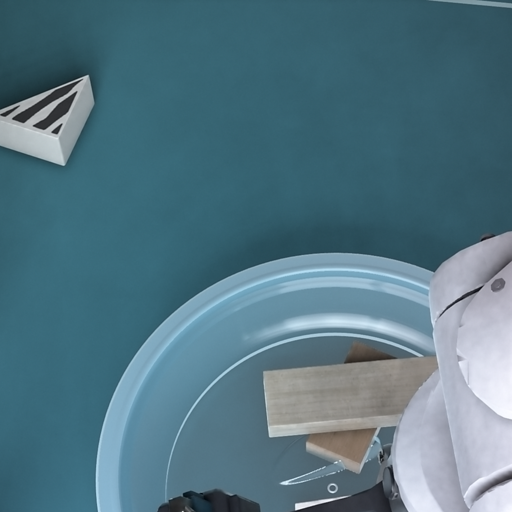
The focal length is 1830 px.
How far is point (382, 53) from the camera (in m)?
1.016
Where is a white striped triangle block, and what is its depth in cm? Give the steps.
Pixel: (55, 117)
Edge pixels: (36, 95), (63, 165)
Apparent size = √((63 − 36)² + (165 − 95)²) = 75 px
True size ≈ 4.1 cm
Depth = focal length × true size ÷ apparent size = 1830 × 4.1 ÷ 75 = 100.0 cm
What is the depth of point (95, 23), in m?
1.032
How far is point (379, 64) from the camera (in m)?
1.013
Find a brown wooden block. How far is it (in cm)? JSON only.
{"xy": [347, 451], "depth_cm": 89.5}
